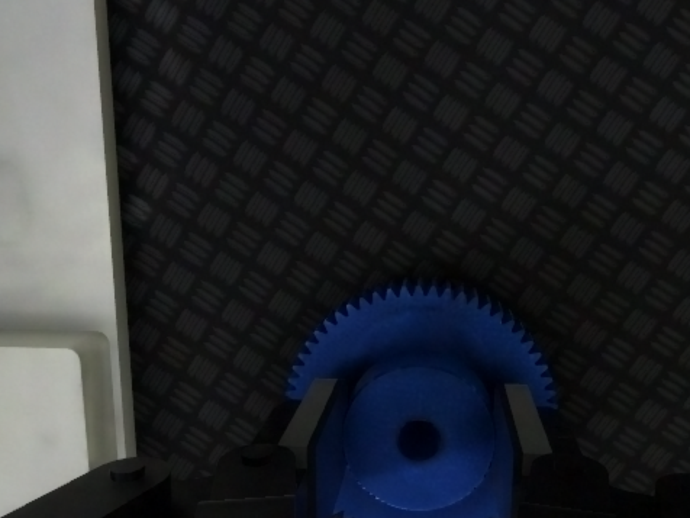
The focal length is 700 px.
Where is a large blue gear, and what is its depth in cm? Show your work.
Location: (426, 372)
Edge pixels: (342, 443), (544, 360)
Span in the image = sqrt((544 - 342)^2 + (443 - 360)^2) = 218 px
Physical span: about 4.8 cm
Depth = focal length * physical span / span in the image = 700 * 4.8 / 218 = 15.4 cm
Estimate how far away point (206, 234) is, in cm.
16.7
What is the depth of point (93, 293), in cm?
16.4
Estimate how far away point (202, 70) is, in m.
0.160
